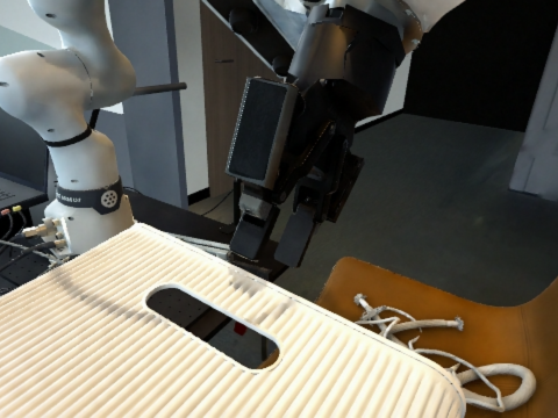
Please report the distance between the lens and the thick white rope @ (x=516, y=398). In inches, please. Leave out the unit. -> 23.3
Point (x=377, y=44) is how far from the camera? In inches, please. Leave out the unit. -> 9.7
Guess how far point (x=342, y=369) is from the lens. In inches, please. Leave out the unit. -> 8.4
please estimate depth for point (x=81, y=197)
In inches, please. Leave out the unit. -> 30.1
Taking 5.7 inches as the threshold, is point (x=74, y=357) beyond it from the camera? True or false? -> true
Which is nearer to us in this shot, point (x=273, y=34) or point (x=446, y=305)? -> point (x=273, y=34)
